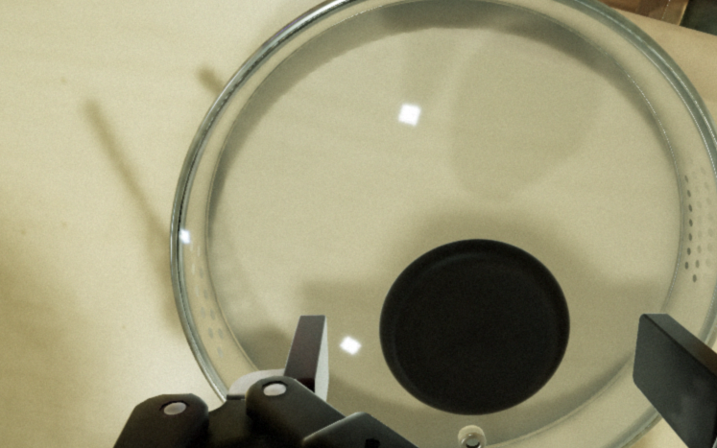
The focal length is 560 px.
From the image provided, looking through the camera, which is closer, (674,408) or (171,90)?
(674,408)

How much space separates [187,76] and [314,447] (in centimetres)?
17.1

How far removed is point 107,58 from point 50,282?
0.100 m

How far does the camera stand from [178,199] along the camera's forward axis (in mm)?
199

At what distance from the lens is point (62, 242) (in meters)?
0.239

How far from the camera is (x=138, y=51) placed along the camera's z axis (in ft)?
0.715

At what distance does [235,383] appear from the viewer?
0.124 m

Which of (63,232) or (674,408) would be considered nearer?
(674,408)

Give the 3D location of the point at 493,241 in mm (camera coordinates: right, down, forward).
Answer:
(37, 5, 153)

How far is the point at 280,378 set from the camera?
114 millimetres

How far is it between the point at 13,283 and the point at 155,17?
13.1 centimetres

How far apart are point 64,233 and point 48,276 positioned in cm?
2.2

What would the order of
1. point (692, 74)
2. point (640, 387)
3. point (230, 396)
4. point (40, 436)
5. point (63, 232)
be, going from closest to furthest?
point (230, 396) < point (640, 387) < point (692, 74) < point (63, 232) < point (40, 436)

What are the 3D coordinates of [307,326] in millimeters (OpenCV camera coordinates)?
(-13, 27, 145)

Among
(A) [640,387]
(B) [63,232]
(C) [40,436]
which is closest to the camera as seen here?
(A) [640,387]

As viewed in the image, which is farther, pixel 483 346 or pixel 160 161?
pixel 160 161

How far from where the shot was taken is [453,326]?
15.7 cm

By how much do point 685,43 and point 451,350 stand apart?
0.505ft

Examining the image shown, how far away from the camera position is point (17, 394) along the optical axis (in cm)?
25.9

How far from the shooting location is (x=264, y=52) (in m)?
0.186

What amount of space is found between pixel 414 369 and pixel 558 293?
0.045 metres

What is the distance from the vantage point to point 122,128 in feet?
0.741

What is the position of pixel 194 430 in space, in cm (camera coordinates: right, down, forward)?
(-2.9, 3.7, 10.0)
